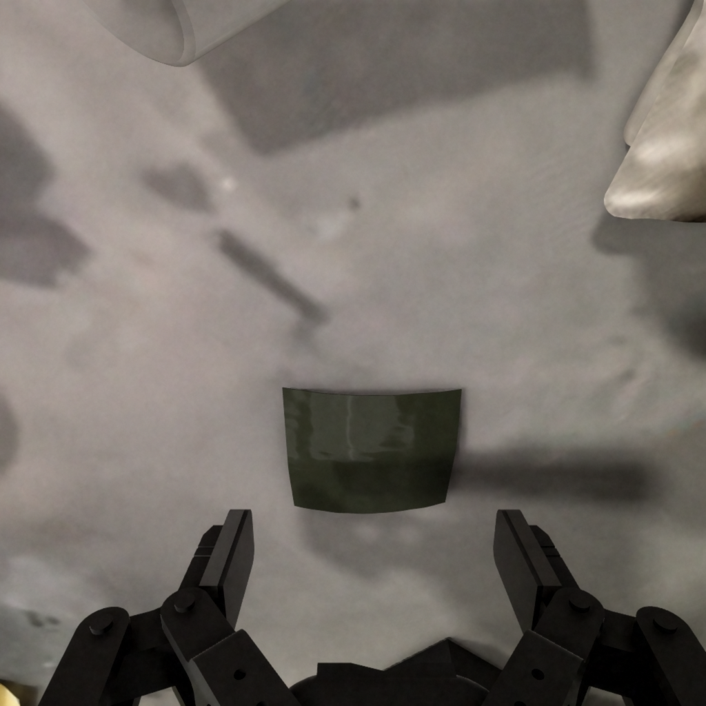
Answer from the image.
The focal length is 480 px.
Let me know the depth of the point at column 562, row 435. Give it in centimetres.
Depth: 20.7 centimetres.
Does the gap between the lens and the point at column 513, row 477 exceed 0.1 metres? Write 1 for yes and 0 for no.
1
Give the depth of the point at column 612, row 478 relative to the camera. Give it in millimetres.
About 221 millimetres from the camera.
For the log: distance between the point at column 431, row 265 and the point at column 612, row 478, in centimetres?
approx 13.9 centimetres
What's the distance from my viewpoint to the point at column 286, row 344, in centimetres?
I'd say 18.3 centimetres.
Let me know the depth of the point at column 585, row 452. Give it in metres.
The point at column 585, row 452 sits about 0.212 metres away.
